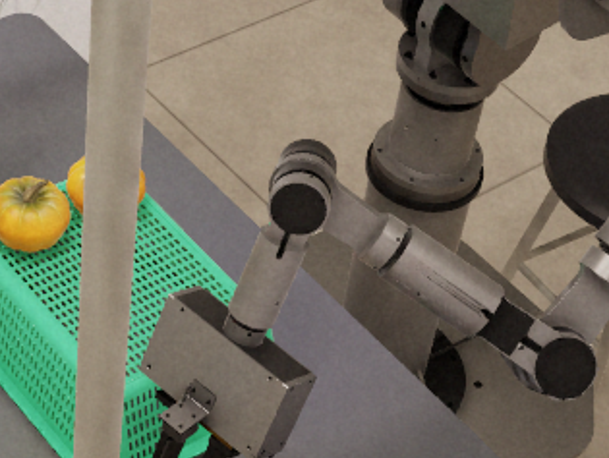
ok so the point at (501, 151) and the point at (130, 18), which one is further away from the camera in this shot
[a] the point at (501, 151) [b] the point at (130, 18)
[a]
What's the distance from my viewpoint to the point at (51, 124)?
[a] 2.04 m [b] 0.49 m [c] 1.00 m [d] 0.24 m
[a]
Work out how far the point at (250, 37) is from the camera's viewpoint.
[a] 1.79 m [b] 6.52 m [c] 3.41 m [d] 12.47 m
[c]
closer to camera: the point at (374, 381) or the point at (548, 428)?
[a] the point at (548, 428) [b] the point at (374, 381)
[b]
